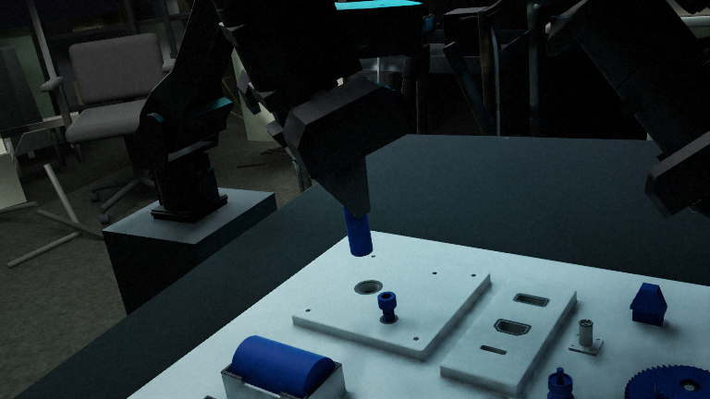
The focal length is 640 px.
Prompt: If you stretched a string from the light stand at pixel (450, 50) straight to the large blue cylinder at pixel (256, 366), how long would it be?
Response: Looks like 80.4 cm.

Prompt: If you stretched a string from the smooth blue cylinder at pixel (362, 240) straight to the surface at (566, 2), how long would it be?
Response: Looks like 190.4 cm.

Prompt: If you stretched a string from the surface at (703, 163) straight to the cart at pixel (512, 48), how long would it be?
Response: Looks like 143.6 cm.

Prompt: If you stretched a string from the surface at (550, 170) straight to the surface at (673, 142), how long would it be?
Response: Looks like 30.9 cm.

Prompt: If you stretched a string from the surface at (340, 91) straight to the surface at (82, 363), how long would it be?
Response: Looks like 29.3 cm.

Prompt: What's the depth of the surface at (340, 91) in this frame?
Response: About 34.0 cm from the camera.

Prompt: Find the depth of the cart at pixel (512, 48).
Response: Its depth is about 169.8 cm.

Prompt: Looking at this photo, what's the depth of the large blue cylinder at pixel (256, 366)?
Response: About 38.5 cm.

